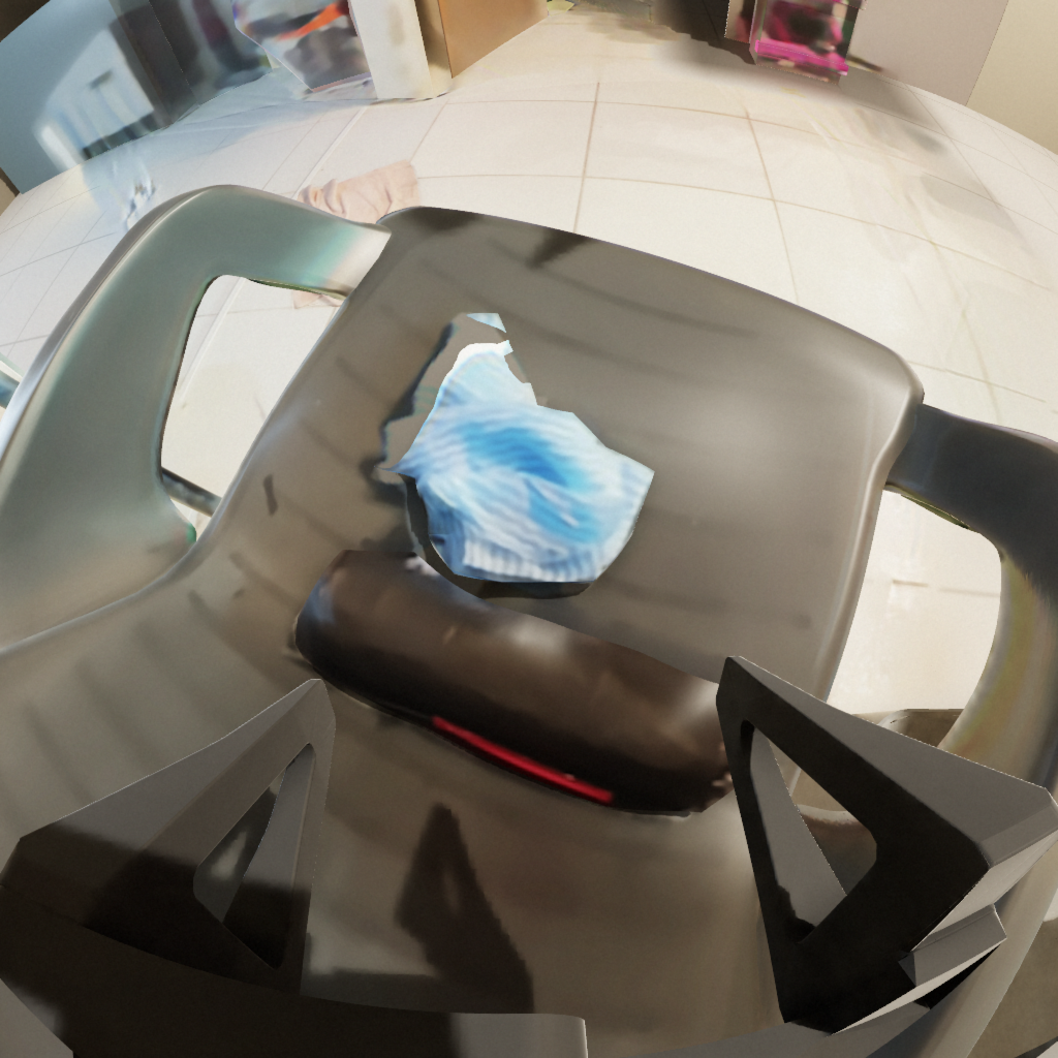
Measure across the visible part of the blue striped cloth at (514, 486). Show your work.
Actual size ≈ 13.0 cm
Edges: (430, 411), (606, 568)
Size in the image = √((606 - 430)² + (568 - 411)²) = 236 px
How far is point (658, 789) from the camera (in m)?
0.230
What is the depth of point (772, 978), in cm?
15.7
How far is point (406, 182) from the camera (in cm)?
100.7
